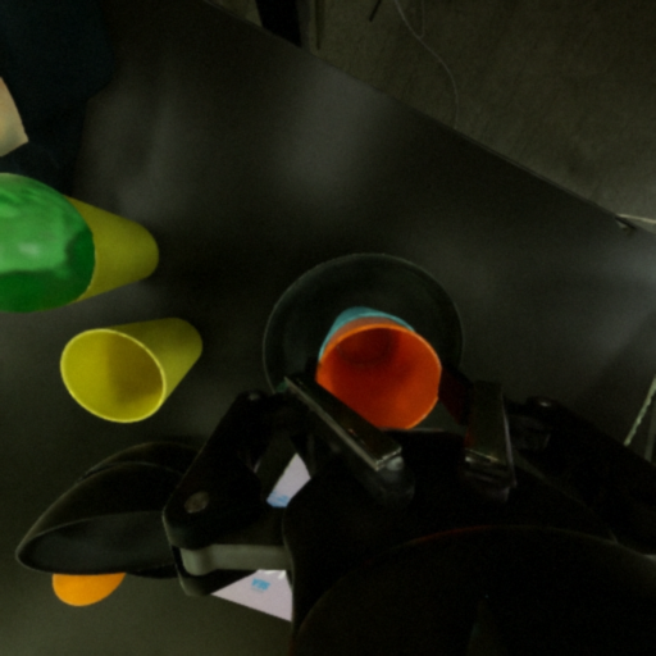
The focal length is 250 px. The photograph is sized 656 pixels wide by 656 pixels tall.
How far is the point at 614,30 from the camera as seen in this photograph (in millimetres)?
763

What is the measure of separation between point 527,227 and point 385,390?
208 millimetres

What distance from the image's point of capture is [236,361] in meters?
0.28

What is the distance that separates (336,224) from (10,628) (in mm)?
802

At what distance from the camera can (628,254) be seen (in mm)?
245

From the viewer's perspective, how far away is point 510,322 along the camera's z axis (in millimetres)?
264

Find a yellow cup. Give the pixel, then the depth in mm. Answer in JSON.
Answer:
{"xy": [113, 373], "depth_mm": 224}

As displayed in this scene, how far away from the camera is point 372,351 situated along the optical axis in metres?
0.23

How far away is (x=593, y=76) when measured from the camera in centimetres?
79.5

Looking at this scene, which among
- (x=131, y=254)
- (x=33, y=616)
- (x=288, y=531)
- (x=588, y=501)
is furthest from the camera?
(x=33, y=616)

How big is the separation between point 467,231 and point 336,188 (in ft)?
0.43

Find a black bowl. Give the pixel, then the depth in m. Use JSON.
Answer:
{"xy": [101, 540], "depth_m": 0.281}

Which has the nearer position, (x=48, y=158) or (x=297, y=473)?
(x=48, y=158)

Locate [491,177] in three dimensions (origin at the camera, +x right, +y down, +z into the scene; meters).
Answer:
(0.148, -0.136, 0.226)

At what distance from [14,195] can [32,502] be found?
1.403 ft

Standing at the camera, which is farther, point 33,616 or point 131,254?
point 33,616

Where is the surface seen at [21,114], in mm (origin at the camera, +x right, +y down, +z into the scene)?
(-211, -147, 173)

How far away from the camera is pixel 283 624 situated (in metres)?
0.40

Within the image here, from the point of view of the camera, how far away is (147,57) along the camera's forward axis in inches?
7.99
